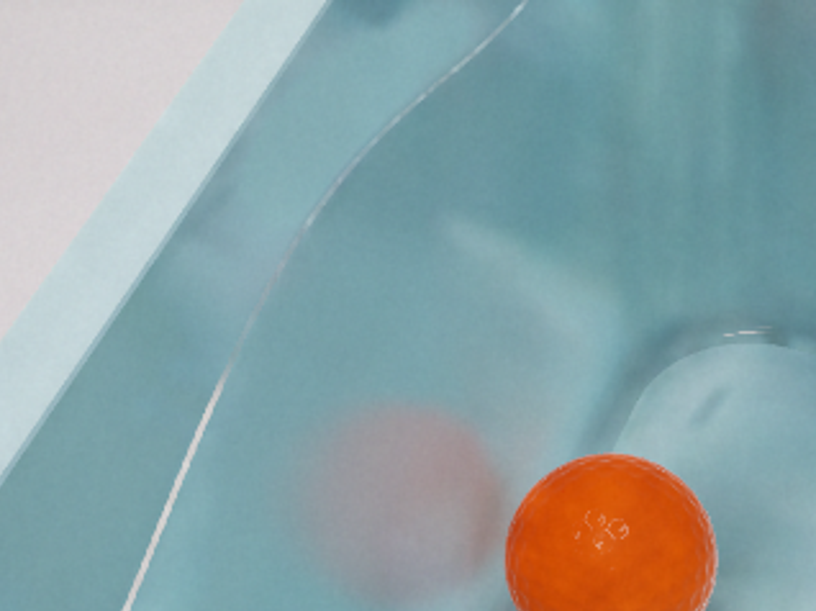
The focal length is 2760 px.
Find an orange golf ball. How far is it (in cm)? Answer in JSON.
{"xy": [640, 553], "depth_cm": 54.3}
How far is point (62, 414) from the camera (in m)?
0.38
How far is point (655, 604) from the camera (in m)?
0.55
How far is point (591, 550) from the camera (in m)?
0.54
